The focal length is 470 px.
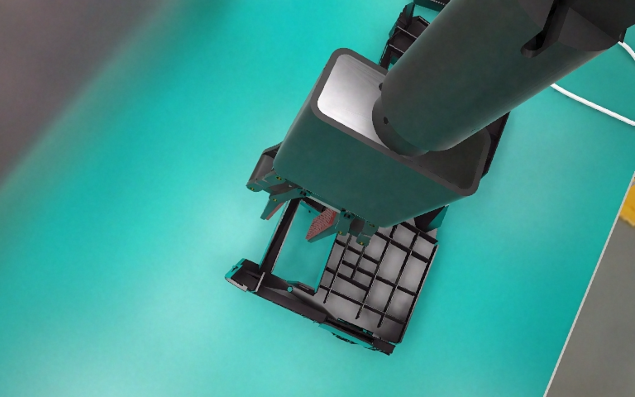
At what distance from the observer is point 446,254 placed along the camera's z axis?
0.510 meters

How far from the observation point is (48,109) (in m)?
0.544

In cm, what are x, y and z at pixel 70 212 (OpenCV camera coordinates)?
(-26.5, 1.6, 50.8)

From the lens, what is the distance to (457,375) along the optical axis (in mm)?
473

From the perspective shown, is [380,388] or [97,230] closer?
[380,388]

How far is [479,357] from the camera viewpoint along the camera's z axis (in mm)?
479

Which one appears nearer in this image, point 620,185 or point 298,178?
point 298,178

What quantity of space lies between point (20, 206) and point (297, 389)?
1.151ft

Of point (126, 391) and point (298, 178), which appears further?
point (126, 391)

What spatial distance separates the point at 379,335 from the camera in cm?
44.4

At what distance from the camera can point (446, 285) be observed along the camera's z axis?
0.500 m

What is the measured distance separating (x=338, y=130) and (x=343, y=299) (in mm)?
259

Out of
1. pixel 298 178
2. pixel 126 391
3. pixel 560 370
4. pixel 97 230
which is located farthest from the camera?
pixel 560 370

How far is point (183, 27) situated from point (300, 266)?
12.95 inches

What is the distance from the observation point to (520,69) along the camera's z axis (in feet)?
0.489

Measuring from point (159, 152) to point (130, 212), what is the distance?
0.074 m

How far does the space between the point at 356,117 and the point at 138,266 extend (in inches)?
13.85

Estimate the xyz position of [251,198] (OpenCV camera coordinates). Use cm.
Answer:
(-7.2, 0.0, 52.1)

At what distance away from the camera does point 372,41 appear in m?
0.588

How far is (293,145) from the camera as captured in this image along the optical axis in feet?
0.861

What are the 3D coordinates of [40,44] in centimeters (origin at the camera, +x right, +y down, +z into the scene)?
(-33.2, -18.5, 56.9)

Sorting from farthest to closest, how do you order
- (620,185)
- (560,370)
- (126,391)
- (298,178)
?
(560,370), (620,185), (126,391), (298,178)

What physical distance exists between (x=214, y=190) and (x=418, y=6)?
1.150 ft
